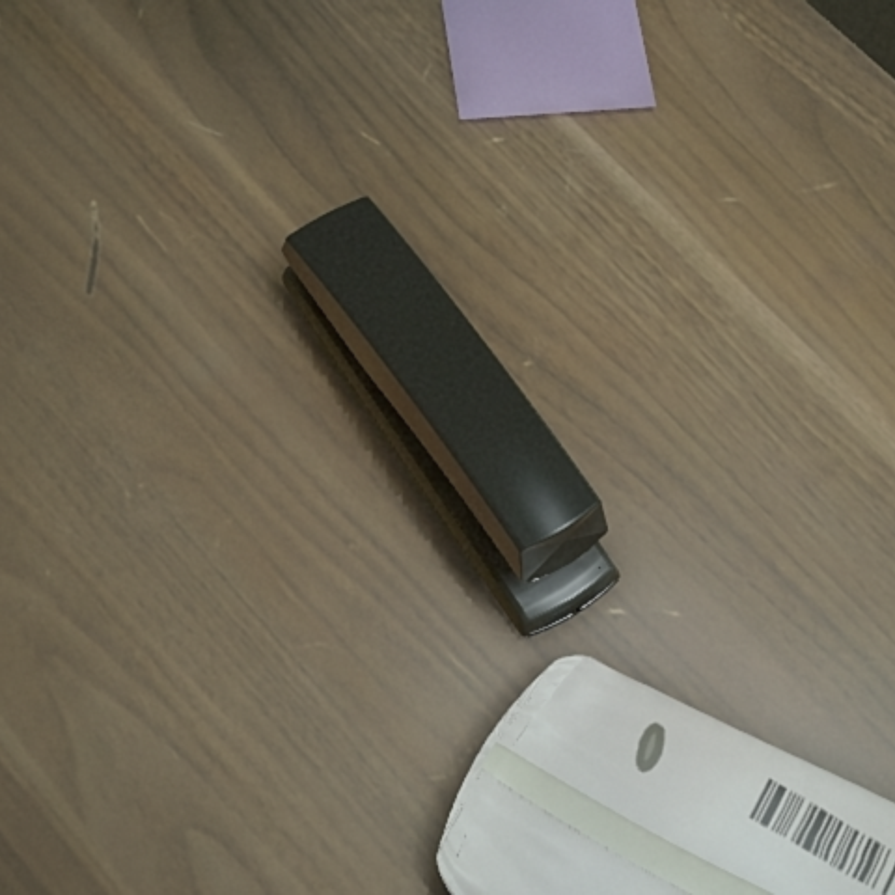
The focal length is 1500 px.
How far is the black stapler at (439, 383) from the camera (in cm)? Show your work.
Physical size ≈ 15.4 cm
Opposite edges: (325, 214), (589, 605)
Size in pixels = √((589 - 325)² + (605 - 214)²) = 472 px
Depth = focal length × physical size / size in pixels = 1500 × 15.4 / 472 = 48.9 cm
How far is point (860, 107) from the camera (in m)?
0.572
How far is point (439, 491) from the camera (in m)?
0.484
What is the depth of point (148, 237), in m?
0.531
